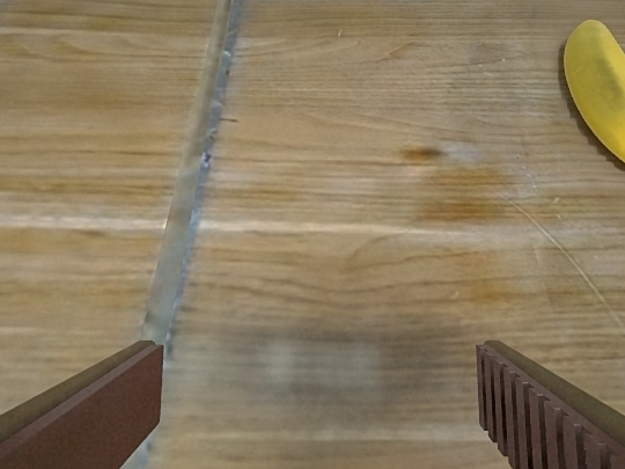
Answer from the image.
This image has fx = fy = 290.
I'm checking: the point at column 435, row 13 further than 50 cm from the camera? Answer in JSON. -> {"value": false}
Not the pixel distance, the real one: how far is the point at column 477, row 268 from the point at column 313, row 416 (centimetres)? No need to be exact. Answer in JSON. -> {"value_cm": 12}
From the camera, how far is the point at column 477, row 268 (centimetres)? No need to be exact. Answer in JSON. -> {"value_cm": 18}
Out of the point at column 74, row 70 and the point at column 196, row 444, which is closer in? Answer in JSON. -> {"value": "point at column 196, row 444"}
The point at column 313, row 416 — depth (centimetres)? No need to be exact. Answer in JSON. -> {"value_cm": 16}
